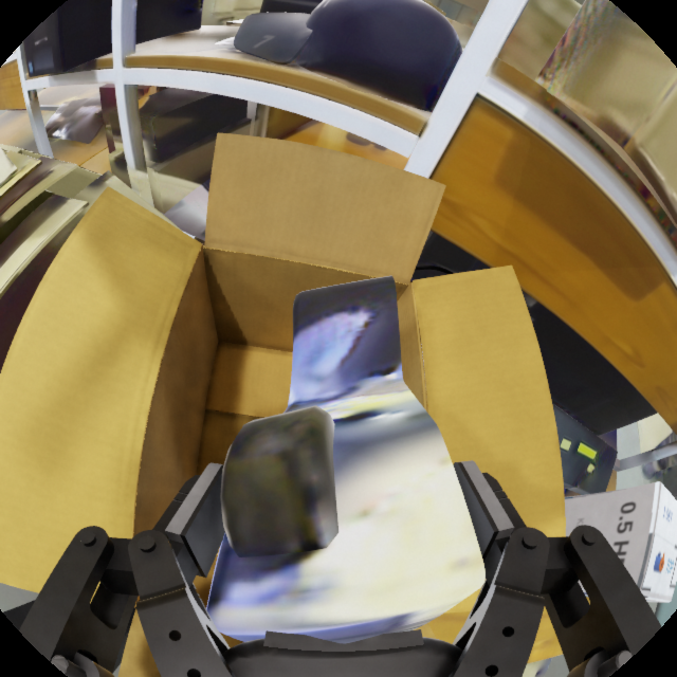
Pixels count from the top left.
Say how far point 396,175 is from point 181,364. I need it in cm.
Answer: About 26.0 centimetres.
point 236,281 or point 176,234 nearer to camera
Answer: Point 176,234.
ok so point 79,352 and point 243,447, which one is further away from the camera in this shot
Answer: Point 79,352.
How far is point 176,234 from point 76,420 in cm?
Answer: About 17.8 centimetres.
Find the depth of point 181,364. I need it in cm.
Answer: About 25.1 centimetres.
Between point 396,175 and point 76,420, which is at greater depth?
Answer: Point 396,175.
